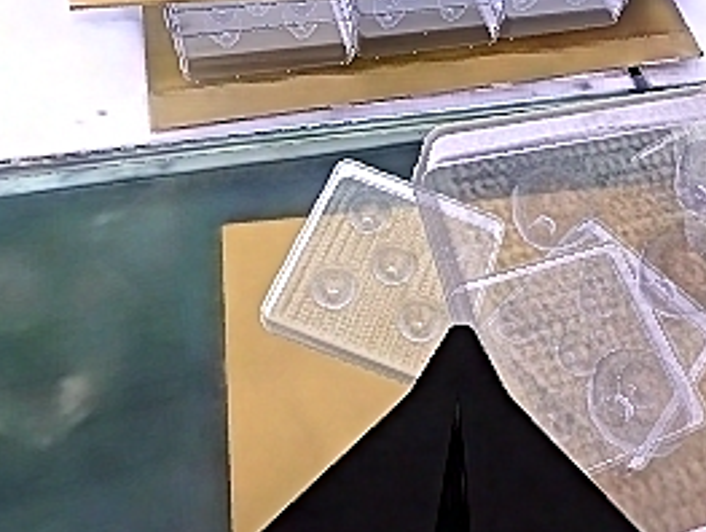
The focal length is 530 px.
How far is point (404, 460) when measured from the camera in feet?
0.206

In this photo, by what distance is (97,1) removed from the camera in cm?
26.1

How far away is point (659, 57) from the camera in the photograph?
0.350 meters

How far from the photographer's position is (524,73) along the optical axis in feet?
1.126

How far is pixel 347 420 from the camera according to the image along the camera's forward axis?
10.27 inches

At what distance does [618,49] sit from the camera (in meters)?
0.353

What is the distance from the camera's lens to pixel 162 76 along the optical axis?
33.6cm

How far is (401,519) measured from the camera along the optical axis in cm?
5.3
